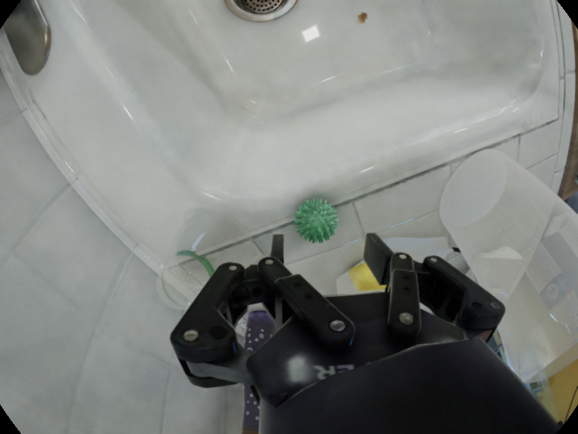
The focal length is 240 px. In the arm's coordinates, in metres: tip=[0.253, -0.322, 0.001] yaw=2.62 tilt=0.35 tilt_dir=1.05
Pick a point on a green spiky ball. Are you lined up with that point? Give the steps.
Green spiky ball: at (308, 219)
Where the gripper would land: (318, 218)
Offset right in the picture ≈ -0.007 m
Offset up in the picture ≈ -0.005 m
Picture right, in the arm's axes = (cos(yaw), sin(yaw)) = (cos(2.62), sin(2.62)) = (-0.867, 0.498)
Picture up, in the arm's axes = (-sin(yaw), cos(yaw)) = (-0.498, -0.867)
Move = offset right · picture right + offset up · picture up = -0.007 · (-0.867, 0.498) + (-0.005) · (-0.498, -0.867) = (0.009, 0.001) m
Target = tip + move = (0.253, -0.322) + (0.009, 0.001) = (0.262, -0.321) m
Length of the move = √(0.009² + 0.001²) = 0.009 m
Lined up (within 0.02 m)? 0.009 < 0.02, so yes
